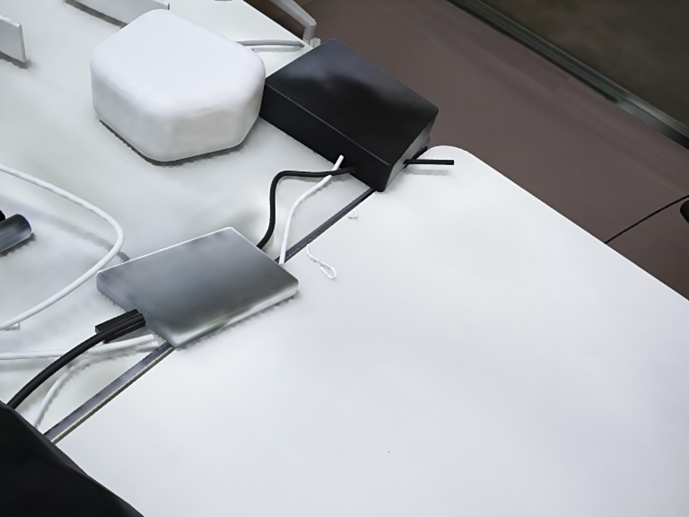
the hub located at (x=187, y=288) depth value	53.3 cm.
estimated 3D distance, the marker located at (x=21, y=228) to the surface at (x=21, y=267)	2.9 cm.
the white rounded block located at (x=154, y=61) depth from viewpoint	61.7 cm.
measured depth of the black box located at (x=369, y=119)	67.9 cm.
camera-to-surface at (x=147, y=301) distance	51.8 cm.
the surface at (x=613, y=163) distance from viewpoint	201.3 cm.
